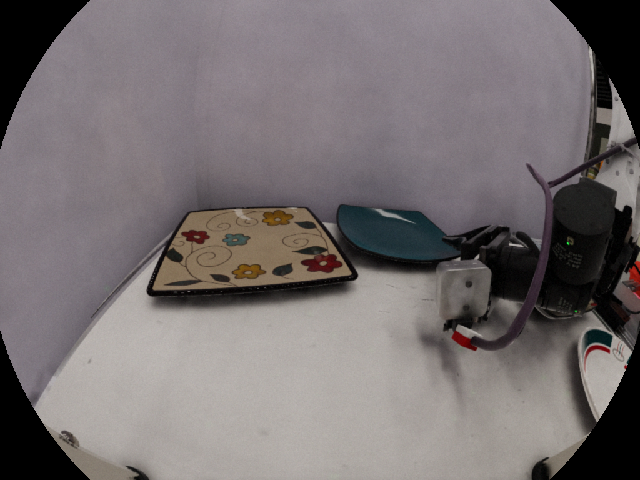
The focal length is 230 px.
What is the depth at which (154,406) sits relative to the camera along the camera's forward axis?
0.095m

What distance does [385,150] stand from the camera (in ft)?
1.310

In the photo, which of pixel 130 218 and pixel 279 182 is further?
pixel 279 182

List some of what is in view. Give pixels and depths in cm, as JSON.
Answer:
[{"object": "teal square plate", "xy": [360, 225], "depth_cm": 37.2}, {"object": "beige square plate", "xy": [310, 254], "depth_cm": 27.4}]

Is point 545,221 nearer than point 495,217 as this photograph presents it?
Yes

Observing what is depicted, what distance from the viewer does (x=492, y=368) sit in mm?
141

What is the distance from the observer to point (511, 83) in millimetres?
298

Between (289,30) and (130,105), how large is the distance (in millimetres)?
297

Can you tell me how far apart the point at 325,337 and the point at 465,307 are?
0.113 metres

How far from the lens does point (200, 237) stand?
0.932 ft

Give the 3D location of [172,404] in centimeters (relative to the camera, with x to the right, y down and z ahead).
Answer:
(-9.8, 10.9, 10.2)

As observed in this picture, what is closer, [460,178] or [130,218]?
[130,218]

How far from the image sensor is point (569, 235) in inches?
3.47

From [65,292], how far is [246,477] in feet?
0.779

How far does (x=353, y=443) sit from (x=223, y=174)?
46.7cm

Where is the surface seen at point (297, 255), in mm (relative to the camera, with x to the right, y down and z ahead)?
(-27, 18, 272)

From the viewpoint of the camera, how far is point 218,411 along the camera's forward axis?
10.8 centimetres

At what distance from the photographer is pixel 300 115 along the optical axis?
37.2cm
